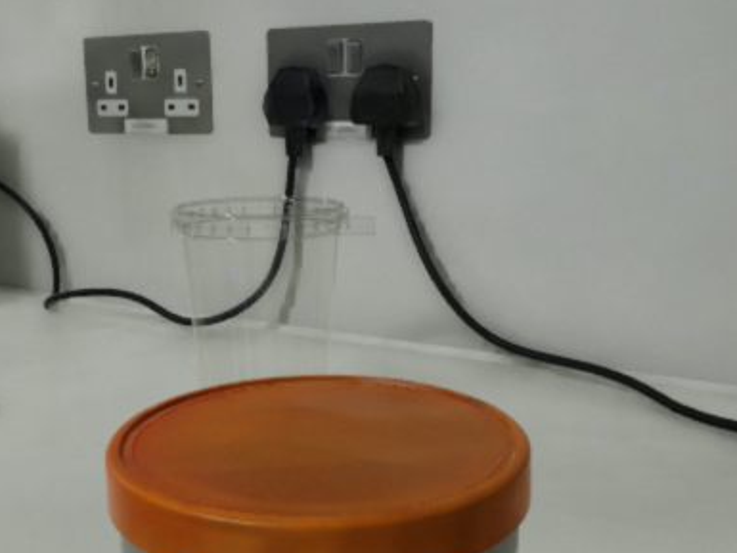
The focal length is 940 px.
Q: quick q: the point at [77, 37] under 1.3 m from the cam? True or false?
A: True.
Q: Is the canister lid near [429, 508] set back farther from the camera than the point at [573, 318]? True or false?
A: False.
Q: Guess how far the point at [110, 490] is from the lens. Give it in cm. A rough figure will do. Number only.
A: 15
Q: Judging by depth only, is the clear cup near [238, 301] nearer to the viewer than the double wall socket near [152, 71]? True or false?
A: True.
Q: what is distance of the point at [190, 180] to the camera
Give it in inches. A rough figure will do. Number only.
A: 32
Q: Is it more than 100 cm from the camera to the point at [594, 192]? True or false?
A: False.
